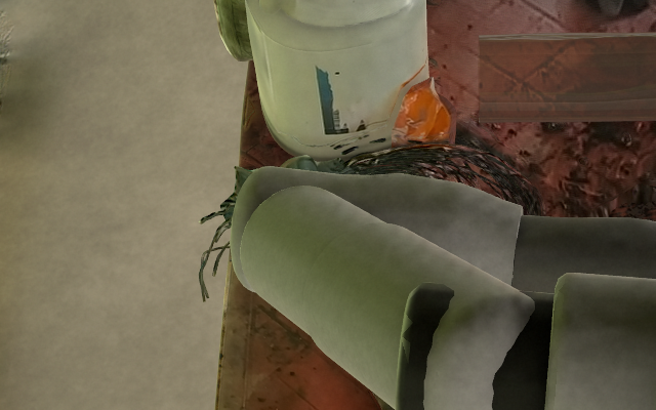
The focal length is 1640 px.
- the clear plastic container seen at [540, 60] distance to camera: 1.6 m
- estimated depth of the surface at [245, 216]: 1.1 m
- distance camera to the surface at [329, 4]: 1.5 m
